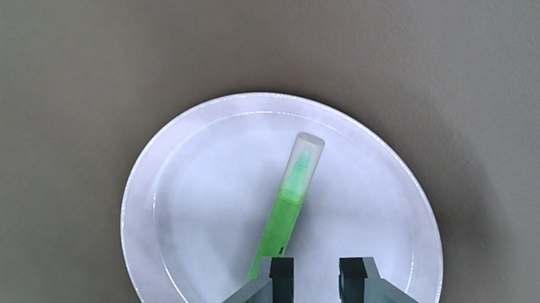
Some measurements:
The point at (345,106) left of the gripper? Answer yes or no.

no

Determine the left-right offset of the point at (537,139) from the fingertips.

right: 11.1 cm

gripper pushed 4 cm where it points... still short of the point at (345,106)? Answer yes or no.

yes

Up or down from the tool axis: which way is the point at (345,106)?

up

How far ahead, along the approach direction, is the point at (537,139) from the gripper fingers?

~3.0 cm

